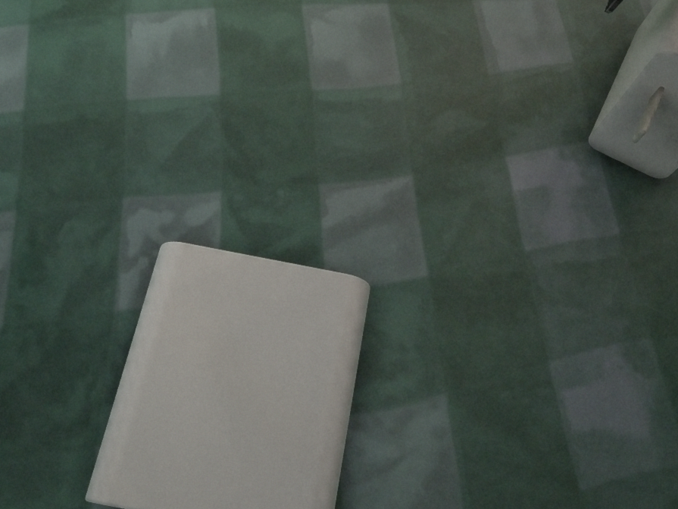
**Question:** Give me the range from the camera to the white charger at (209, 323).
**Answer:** 155 mm.

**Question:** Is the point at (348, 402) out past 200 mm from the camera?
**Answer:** No.

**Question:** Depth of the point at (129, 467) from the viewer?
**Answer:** 142 mm.

